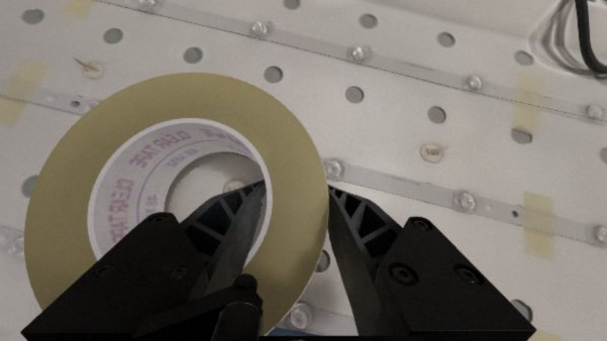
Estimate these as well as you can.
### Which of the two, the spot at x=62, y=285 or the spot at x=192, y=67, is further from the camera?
the spot at x=192, y=67

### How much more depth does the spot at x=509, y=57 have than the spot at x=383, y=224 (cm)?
Around 12.0 cm, I think.

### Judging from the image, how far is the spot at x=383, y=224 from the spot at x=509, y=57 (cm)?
Best guess: 24.3 cm.

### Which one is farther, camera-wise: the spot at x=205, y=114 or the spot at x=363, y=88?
Looks like the spot at x=363, y=88.

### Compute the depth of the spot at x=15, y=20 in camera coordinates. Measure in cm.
Close to 17.4 cm.

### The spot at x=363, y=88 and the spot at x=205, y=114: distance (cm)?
About 14.0 cm.

